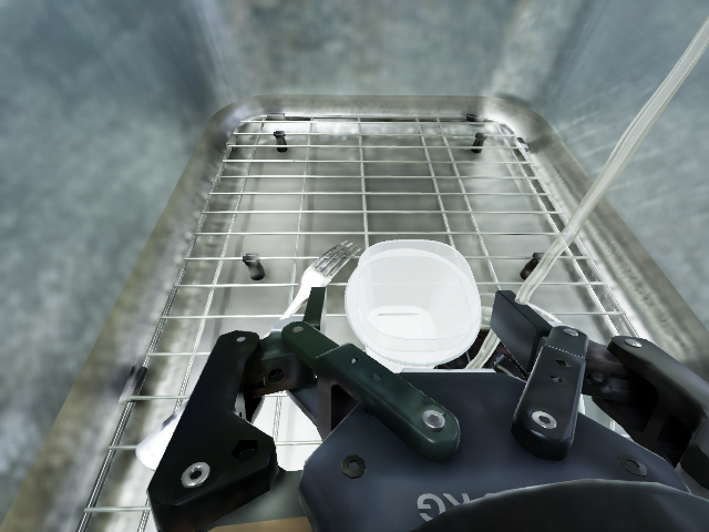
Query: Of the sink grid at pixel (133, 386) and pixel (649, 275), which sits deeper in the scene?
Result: Pixel (649, 275).
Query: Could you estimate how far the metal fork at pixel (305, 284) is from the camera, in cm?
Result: ~23.3 cm.
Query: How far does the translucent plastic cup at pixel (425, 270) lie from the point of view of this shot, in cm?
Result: ~20.5 cm.
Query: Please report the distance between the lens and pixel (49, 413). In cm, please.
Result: ~16.5 cm.
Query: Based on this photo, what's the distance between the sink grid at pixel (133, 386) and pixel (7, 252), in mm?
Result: ~96 mm.
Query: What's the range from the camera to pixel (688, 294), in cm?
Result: ~21.8 cm.
